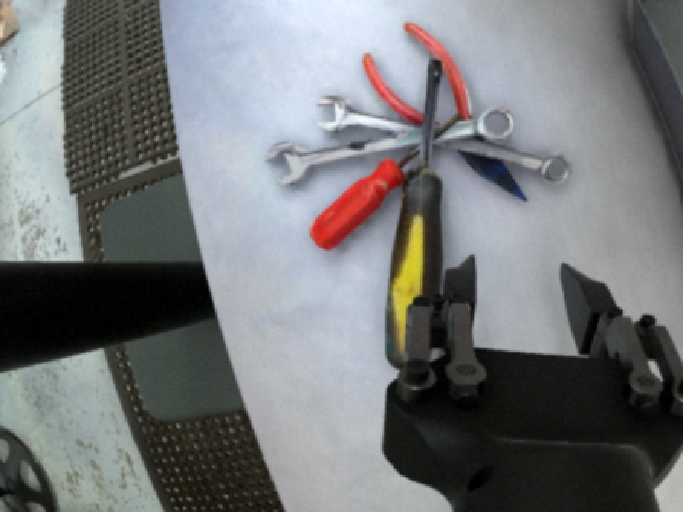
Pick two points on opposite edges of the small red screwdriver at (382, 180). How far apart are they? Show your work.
Actual size ≈ 8.4 cm
Endpoints: (314, 242), (420, 147)
Apparent size = sqrt((420 - 314)^2 + (242 - 147)^2) = 142 px
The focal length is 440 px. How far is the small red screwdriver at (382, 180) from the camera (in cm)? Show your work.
Distance from the camera = focal length * actual size / apparent size = 440 * 8.4 / 142 = 26.0 cm
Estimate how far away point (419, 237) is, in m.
0.235
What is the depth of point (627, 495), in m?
0.062
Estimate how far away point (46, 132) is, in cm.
136.1
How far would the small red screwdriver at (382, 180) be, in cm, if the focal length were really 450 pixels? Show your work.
Distance from the camera = focal length * actual size / apparent size = 450 * 8.4 / 142 = 26.6 cm
